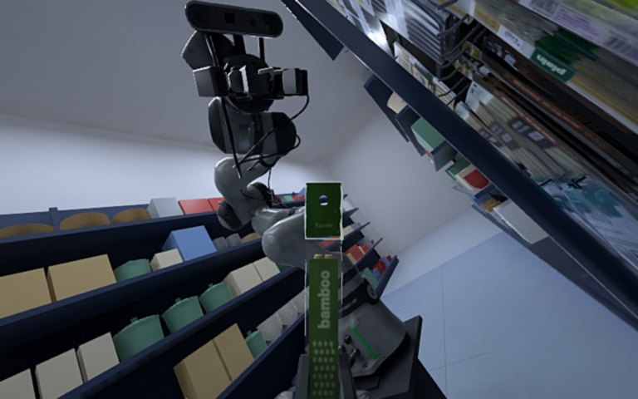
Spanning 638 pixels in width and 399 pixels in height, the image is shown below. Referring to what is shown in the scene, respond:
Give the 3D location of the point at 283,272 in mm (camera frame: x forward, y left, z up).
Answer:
(1750, 303, -623)

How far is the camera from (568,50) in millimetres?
192

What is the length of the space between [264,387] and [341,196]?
183.3cm

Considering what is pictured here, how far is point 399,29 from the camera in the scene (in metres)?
0.491

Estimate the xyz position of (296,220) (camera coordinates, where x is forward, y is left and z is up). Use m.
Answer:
(0.531, 0.059, -0.055)

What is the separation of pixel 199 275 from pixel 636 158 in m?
1.987

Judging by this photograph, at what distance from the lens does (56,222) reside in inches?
47.81

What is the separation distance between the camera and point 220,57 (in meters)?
0.299

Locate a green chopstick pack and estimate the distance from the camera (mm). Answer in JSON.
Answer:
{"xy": [326, 357], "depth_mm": 130}

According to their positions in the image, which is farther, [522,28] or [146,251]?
[146,251]

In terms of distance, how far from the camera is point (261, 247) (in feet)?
6.528

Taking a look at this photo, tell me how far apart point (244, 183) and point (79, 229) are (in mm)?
1110

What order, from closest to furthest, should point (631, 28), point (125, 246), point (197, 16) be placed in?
point (631, 28), point (197, 16), point (125, 246)

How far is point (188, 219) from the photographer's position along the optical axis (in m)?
1.518

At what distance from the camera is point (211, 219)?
171.9 centimetres

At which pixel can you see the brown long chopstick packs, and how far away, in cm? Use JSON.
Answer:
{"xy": [555, 139], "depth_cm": 35.7}

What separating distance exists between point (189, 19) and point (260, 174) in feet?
1.284

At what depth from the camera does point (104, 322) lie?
43.62 inches

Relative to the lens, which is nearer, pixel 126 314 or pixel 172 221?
pixel 126 314
